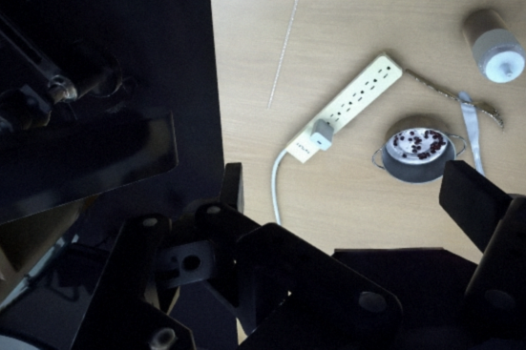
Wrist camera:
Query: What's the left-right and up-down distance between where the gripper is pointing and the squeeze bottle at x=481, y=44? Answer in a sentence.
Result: The gripper is lined up with the squeeze bottle at x=481, y=44 once it moves 23.6 cm right and 2.3 cm up.
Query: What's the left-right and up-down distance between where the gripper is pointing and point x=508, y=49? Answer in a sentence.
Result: The gripper is lined up with point x=508, y=49 once it moves 24.6 cm right and 2.1 cm up.
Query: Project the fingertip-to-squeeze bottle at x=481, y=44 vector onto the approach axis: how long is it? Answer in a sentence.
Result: Along the tool axis, the squeeze bottle at x=481, y=44 sits beyond the tool tip by 32.0 cm.
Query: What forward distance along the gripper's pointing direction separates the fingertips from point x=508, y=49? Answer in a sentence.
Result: Looking down the gripper's axis, the fingertips are behind point x=508, y=49 by 28.1 cm.
